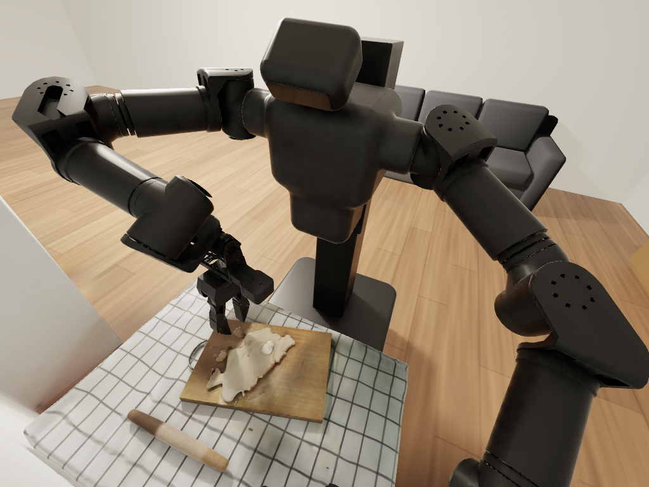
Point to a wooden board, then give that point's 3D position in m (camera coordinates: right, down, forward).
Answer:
(300, 396), at (-0.052, 0.326, 0.565)

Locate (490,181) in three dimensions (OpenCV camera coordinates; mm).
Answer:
(266, -99, 422)

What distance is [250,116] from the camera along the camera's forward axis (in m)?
0.57

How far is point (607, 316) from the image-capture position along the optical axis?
11.46 inches

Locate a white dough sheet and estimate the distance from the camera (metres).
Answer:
(249, 366), 0.599 metres

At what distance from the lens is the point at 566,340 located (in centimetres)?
29.0

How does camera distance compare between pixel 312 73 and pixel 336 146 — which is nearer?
pixel 312 73

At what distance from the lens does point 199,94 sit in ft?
1.80

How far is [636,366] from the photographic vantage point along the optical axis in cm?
26.8

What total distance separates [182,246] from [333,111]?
0.35 meters

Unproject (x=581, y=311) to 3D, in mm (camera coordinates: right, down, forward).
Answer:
(288, 76, 296)

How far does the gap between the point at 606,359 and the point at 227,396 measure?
1.968 feet

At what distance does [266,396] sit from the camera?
1.837 ft

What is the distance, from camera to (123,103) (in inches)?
19.18

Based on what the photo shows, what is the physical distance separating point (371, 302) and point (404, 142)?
0.95m

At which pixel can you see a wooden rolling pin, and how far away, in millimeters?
(170, 431), 495 millimeters

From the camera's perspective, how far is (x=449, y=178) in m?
0.45

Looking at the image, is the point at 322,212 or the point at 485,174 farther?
the point at 322,212

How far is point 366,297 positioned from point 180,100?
1.09m
